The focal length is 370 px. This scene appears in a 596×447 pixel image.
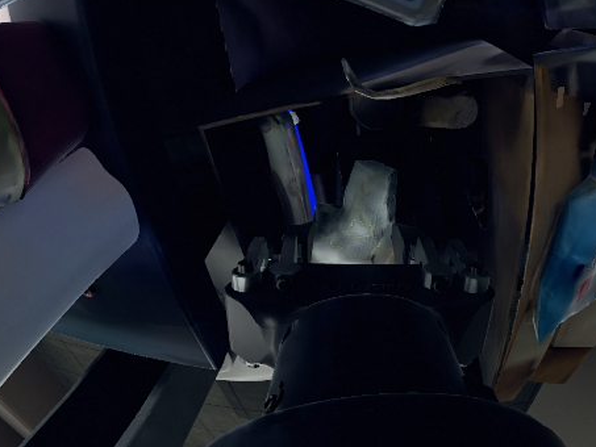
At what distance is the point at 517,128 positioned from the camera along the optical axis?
7.75 inches

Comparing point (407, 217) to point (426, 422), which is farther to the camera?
point (407, 217)

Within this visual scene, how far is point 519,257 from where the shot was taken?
22.4 cm

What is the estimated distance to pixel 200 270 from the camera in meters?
0.31

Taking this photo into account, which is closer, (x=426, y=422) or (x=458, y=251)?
(x=426, y=422)

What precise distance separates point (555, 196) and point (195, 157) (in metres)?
0.81

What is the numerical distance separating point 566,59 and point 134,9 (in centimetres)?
85.8

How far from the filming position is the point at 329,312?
8.7 centimetres

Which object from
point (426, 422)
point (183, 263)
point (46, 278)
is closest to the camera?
point (426, 422)

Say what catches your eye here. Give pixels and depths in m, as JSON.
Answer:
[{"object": "pink tub", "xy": [21, 55], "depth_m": 0.147}, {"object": "blue wipes pack", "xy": [572, 257], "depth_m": 0.207}]

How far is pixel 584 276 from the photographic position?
214mm

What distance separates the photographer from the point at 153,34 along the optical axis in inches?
28.49

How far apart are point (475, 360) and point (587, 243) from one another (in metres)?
0.23

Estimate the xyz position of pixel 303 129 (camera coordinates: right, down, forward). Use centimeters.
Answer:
(0.4, -8.5, 32.6)

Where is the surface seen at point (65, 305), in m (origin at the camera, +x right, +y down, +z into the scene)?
(-0.127, 0.047, 0.172)

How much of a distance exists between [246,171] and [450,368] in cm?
23.8

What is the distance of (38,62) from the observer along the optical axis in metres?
0.16

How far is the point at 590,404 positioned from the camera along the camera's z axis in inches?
31.26
